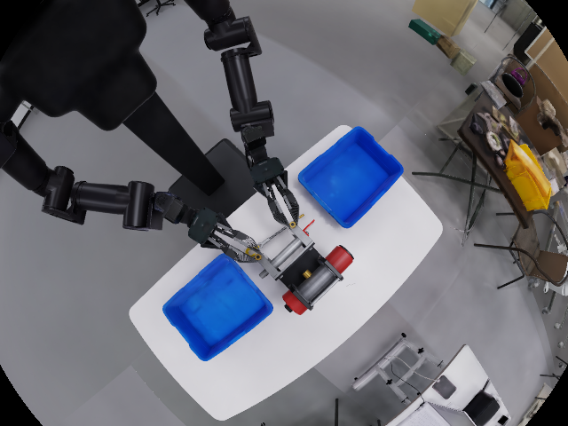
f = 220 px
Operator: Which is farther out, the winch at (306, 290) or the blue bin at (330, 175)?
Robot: the blue bin
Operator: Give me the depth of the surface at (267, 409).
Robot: roughly 1197 mm
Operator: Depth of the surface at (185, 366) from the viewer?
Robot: roughly 640 mm
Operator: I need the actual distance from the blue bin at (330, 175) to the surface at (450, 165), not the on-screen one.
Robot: roughly 1549 mm
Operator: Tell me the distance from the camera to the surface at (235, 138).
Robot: roughly 1667 mm
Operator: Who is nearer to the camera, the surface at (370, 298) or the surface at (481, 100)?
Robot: the surface at (370, 298)
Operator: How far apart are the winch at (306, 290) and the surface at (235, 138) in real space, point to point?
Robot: roughly 1454 mm
